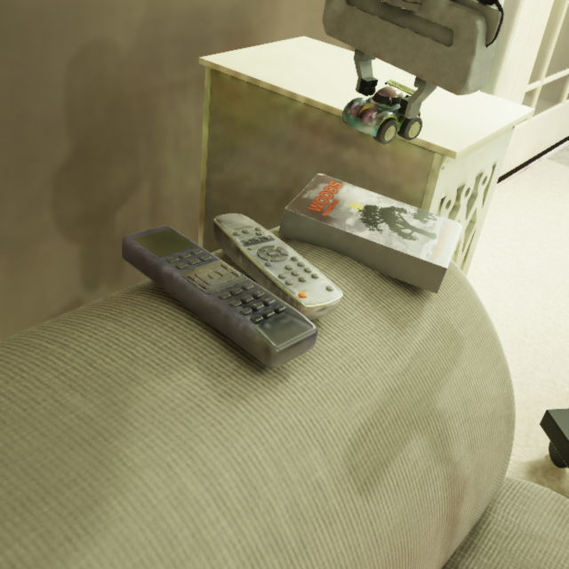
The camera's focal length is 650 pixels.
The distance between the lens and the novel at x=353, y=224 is 66.1cm.
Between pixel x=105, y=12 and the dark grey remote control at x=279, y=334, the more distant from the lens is pixel x=105, y=12.
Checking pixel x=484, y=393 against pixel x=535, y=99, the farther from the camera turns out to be pixel x=535, y=99.
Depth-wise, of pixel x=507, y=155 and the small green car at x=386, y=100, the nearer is the small green car at x=386, y=100.
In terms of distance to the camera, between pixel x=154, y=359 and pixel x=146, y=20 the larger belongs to pixel x=146, y=20.
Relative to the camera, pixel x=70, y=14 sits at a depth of 88.1cm.
